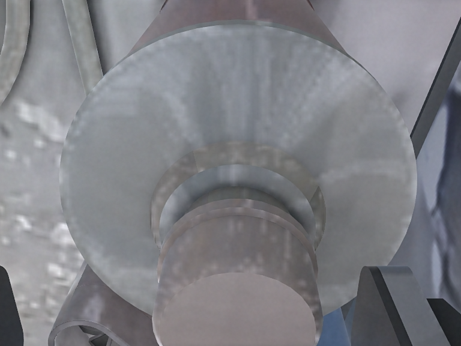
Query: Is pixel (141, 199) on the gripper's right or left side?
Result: Left
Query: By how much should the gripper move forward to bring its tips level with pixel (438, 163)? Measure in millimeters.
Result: 157 millimeters
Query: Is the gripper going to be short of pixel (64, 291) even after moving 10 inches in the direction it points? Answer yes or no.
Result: No
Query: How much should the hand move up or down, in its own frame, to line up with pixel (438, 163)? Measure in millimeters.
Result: Down: 50 millimeters
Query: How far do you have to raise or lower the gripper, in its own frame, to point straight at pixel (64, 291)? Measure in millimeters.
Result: Down: 158 millimeters
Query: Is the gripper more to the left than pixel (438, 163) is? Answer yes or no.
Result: Yes
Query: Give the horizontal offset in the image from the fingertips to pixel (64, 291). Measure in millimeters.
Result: Left: 100 millimeters
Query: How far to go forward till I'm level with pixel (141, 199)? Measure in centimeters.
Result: 3.1 centimeters
